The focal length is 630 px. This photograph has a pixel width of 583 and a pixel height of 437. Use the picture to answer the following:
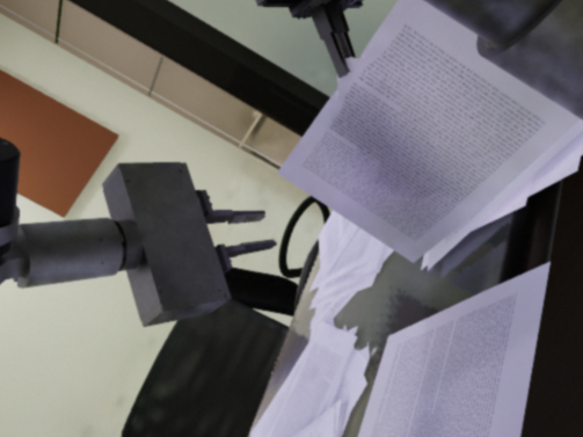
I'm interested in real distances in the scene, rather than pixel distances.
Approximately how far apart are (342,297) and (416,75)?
1.788 feet

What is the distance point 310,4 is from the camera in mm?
642

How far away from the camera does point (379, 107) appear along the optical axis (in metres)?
0.68

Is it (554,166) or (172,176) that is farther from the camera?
(554,166)

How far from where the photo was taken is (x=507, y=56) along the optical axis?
15.67 inches

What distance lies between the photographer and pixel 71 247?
0.51 meters

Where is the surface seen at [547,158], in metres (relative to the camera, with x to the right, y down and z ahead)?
(0.267, -0.063, 0.663)

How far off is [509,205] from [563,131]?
105 mm

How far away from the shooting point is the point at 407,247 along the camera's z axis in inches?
31.37

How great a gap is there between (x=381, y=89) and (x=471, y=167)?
5.10 inches

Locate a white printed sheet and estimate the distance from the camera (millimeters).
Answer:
[486, 350], 598 millimeters

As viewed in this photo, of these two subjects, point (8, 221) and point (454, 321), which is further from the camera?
point (454, 321)

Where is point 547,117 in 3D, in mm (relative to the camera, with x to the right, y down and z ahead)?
(251, -99, 624)

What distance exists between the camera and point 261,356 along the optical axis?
65.29 inches

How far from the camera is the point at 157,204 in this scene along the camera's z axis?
583 mm

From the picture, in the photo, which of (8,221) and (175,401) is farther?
(175,401)

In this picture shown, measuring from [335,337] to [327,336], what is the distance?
1.70 inches

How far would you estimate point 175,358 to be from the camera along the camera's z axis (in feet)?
5.52
